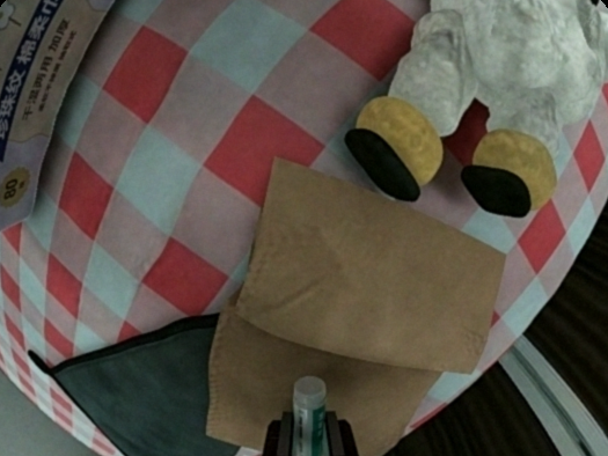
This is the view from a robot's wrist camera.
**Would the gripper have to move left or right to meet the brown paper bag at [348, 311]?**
right

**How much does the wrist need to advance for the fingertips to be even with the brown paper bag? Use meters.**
0.011 m

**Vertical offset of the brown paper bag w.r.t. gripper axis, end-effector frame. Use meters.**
0.066 m up

